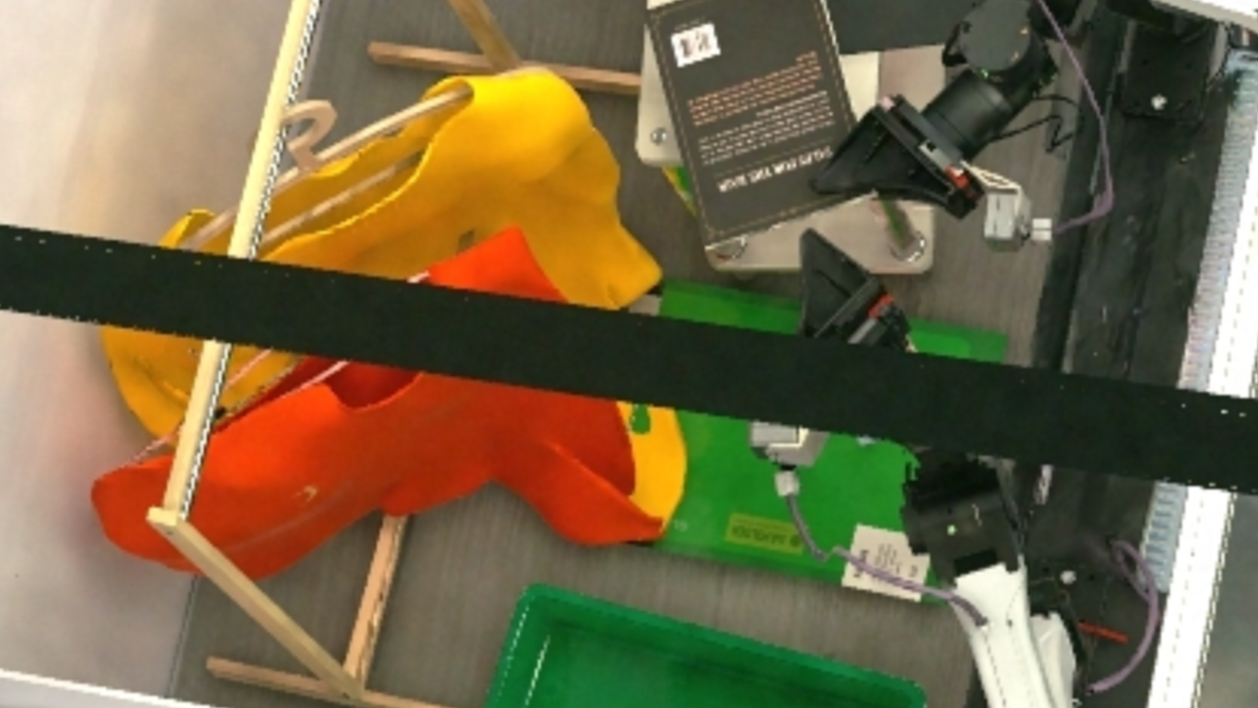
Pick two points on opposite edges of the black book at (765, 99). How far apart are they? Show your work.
Actual span ~ 14.7 cm
Endpoints: (671, 124), (845, 79)
Span in the image = sqrt((845 - 671)**2 + (124 - 79)**2) = 180 px
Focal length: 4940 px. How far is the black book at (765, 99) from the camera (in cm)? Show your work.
Depth = focal length * actual span / span in the image = 4940 * 14.7 / 180 = 403.4 cm
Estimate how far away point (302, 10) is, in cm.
394.2
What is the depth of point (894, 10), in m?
4.082
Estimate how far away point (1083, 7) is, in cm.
392.9
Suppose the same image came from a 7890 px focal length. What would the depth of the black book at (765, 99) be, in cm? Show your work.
Depth = focal length * actual span / span in the image = 7890 * 14.7 / 180 = 644.4 cm
